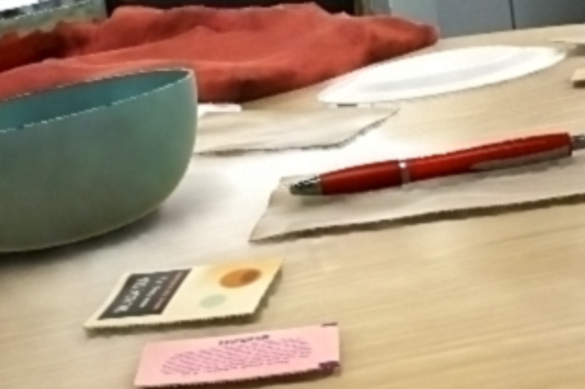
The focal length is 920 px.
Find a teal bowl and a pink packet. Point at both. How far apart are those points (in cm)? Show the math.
Teal bowl: at (94, 149), depth: about 42.1 cm
Pink packet: at (198, 362), depth: about 28.2 cm
Offset in the image plane: about 9.3 cm
Depth offset = 42.1 - 28.2 = 13.9 cm
Distance = sqrt(offset in the image plane^2 + depth offset^2) = sqrt(9.3^2 + 13.9^2) = 16.7 cm
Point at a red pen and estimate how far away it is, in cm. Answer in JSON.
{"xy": [470, 157], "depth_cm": 41.8}
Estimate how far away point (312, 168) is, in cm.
52.2
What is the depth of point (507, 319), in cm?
27.6
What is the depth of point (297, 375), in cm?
27.0
